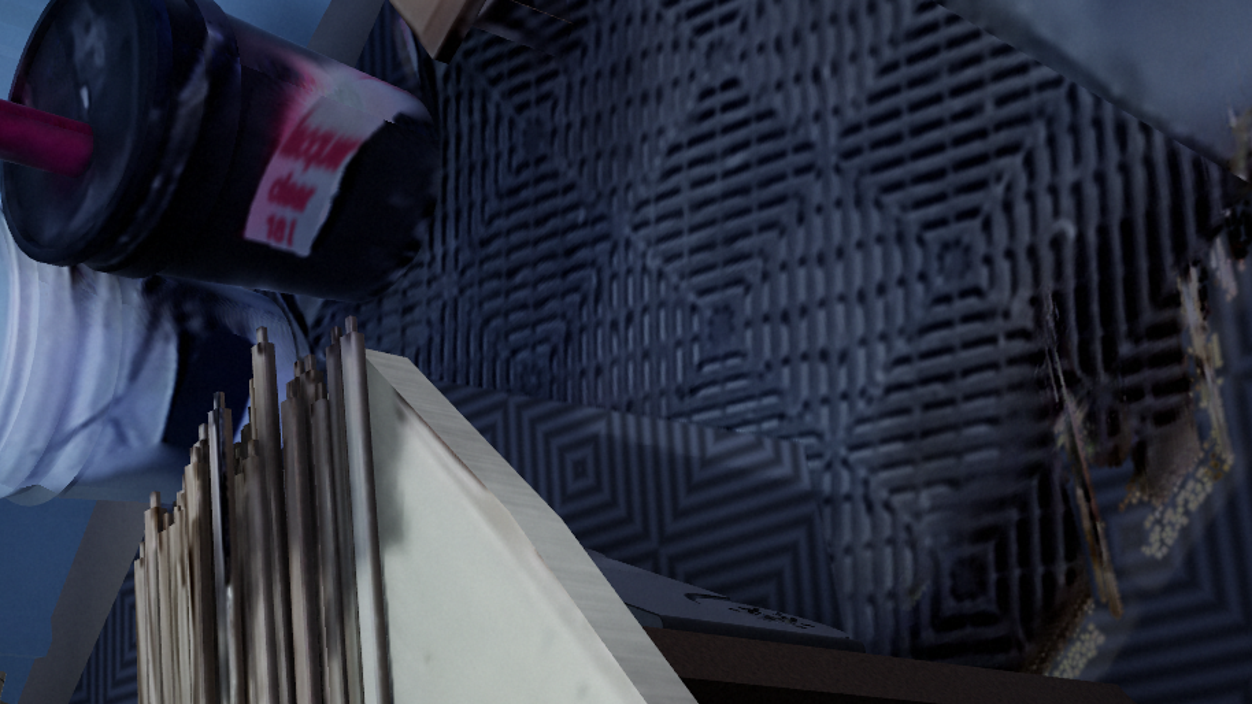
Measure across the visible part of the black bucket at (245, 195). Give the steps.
True size ≈ 27.4 cm
Edges: (243, 287), (316, 52)
Apparent size = √((316 - 243)² + (287 - 52)²) = 246 px
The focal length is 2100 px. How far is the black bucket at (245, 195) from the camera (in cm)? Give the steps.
Distance = focal length · true size / apparent size = 2100 · 27.4 / 246 = 233.9 cm
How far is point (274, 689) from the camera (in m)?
1.130
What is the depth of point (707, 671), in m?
1.292
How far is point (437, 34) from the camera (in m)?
2.191
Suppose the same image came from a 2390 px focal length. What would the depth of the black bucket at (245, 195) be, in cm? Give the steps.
Distance = focal length · true size / apparent size = 2390 · 27.4 / 246 = 266.2 cm
